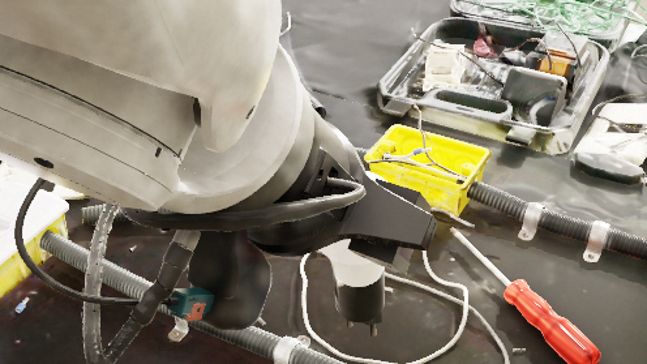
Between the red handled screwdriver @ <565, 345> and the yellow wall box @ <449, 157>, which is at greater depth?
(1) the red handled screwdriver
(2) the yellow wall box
(2) the yellow wall box
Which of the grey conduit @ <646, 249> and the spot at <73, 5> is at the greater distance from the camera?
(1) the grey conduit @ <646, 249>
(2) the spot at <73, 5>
(1) the grey conduit @ <646, 249>
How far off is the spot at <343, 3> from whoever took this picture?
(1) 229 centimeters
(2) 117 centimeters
(2) 117 centimeters
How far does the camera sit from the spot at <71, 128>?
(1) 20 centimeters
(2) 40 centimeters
(1) 20 centimeters
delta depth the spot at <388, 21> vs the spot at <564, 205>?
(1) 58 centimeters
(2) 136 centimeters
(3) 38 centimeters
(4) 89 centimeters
(3) 38 centimeters
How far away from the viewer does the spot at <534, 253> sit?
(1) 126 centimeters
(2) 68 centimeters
(2) 68 centimeters
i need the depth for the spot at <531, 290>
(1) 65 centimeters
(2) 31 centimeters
(1) 65 centimeters
